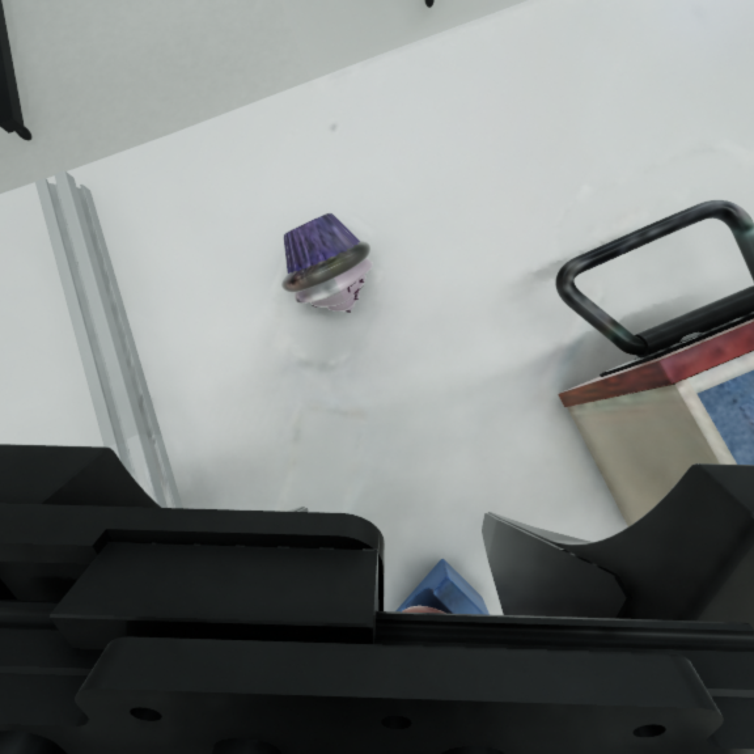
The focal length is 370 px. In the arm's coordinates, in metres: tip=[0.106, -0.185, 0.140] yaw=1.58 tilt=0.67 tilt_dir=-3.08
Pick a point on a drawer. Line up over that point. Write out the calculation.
Drawer: at (704, 348)
Where the gripper would land: (400, 498)
Offset right in the image ≈ 0.108 m
Offset up in the image ≈ 0.067 m
Image right, in the arm's axes = (cos(yaw), sin(yaw)) = (cos(1.58), sin(1.58)) = (-0.009, 1.000)
Image up, in the arm's axes = (-sin(yaw), cos(yaw)) = (-1.000, -0.009)
Move = offset right × image right + offset up × image up = 0.108 × (-0.009, 1.000) + 0.067 × (-1.000, -0.009) = (-0.068, 0.107) m
Goal = tip + move = (0.106, -0.185) + (-0.068, 0.107) = (0.038, -0.078) m
Distance to move = √((-0.068)² + 0.107²) = 0.127 m
Lined up before the move (within 0.02 m)? 0.127 ≥ 0.02, so no
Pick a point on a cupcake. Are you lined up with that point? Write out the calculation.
Cupcake: at (337, 271)
Where the gripper would land: (400, 498)
Offset right in the image ≈ -0.034 m
Offset up in the image ≈ 0.116 m
Image right, in the arm's axes = (cos(yaw), sin(yaw)) = (cos(1.58), sin(1.58)) = (-0.009, 1.000)
Image up, in the arm's axes = (-sin(yaw), cos(yaw)) = (-1.000, -0.009)
Move = offset right × image right + offset up × image up = -0.034 × (-0.009, 1.000) + 0.116 × (-1.000, -0.009) = (-0.116, -0.035) m
Goal = tip + move = (0.106, -0.185) + (-0.116, -0.035) = (-0.010, -0.220) m
Distance to move = √((-0.116)² + (-0.035)²) = 0.121 m
Lined up (within 0.02 m)? 0.121 ≥ 0.02, so no
